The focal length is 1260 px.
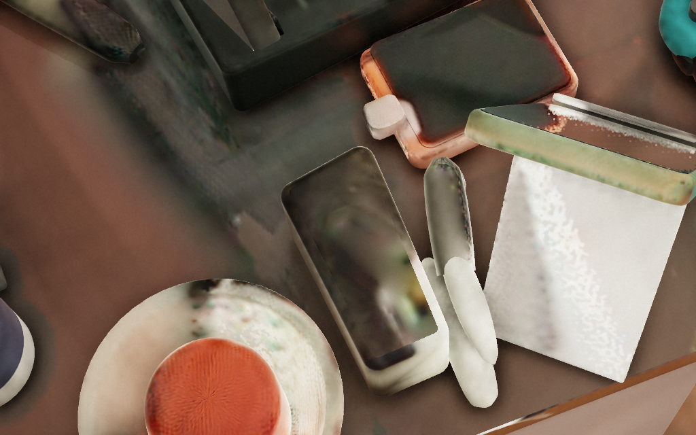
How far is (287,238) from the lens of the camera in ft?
1.764

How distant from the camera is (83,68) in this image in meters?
0.579

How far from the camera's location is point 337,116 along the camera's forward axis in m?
0.559

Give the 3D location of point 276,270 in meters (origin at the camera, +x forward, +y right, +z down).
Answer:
(0.532, -0.030, 0.022)

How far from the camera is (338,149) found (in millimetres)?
553

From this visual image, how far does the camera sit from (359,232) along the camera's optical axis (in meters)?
0.488

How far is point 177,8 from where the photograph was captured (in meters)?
0.570

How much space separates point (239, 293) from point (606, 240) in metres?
0.139

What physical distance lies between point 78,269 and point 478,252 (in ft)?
0.559

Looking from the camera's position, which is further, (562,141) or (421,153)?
(421,153)

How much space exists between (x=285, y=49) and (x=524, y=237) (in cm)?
13.5

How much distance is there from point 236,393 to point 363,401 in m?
0.069

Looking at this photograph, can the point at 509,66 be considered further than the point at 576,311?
Yes

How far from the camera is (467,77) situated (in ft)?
1.794

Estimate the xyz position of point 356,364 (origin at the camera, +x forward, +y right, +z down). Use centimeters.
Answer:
(51.3, 0.3, 6.0)

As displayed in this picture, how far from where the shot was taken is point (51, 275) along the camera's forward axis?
0.539 meters

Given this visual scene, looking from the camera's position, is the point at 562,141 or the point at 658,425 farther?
the point at 658,425
